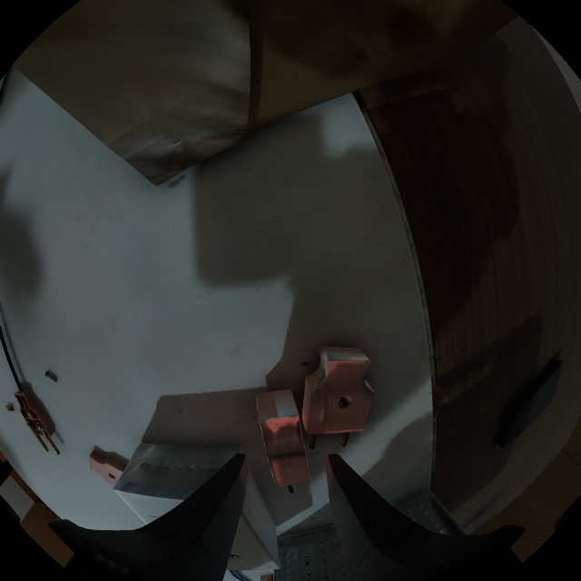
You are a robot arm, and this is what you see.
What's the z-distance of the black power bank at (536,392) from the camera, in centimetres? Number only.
16.1

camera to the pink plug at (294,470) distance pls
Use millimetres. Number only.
90

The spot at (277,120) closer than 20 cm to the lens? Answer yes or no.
Yes

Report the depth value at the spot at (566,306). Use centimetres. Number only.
16.7

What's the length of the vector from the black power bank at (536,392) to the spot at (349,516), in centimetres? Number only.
28.3

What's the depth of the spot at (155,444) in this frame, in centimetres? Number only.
11.5

